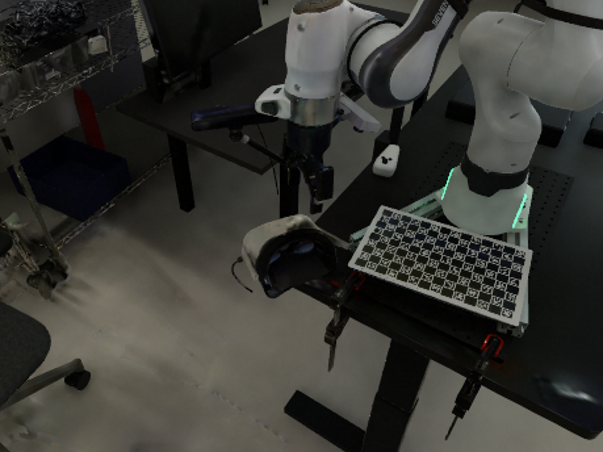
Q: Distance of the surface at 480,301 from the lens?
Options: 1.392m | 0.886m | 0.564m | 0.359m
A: 0.886m
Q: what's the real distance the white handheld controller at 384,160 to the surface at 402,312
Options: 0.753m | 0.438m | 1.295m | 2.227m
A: 0.438m
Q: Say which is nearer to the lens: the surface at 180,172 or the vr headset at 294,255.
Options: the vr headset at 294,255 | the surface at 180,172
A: the vr headset at 294,255
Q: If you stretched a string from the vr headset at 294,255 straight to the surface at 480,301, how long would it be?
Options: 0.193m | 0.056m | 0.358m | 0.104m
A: 0.358m
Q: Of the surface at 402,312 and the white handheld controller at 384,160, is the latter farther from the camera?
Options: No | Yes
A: Yes
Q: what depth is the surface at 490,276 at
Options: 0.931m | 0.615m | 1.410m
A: 0.931m
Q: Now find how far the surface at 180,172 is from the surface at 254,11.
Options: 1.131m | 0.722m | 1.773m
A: 0.722m
